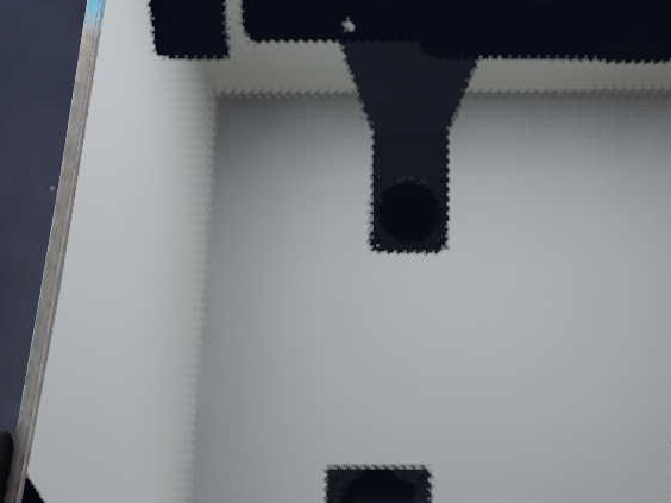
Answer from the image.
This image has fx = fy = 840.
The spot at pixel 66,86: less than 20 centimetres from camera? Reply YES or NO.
NO.
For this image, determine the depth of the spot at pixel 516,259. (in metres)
Approx. 0.091 metres.
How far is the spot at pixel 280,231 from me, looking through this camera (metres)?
Approx. 0.094 metres.
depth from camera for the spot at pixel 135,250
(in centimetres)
Approx. 9.4 centimetres.
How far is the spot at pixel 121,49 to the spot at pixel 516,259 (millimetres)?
Approx. 54 millimetres.
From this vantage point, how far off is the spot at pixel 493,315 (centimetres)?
Approx. 8.9 centimetres.
